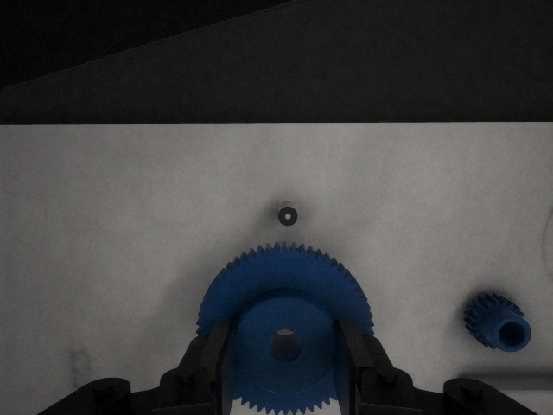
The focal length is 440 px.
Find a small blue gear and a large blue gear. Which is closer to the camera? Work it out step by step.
Small blue gear: at (487, 326), depth ≈ 18.1 cm
Large blue gear: at (263, 283), depth ≈ 15.4 cm
Comparison: 15.4 < 18.1
Closer: large blue gear
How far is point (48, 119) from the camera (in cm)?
19.7
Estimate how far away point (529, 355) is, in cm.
19.8
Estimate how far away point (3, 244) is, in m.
0.197
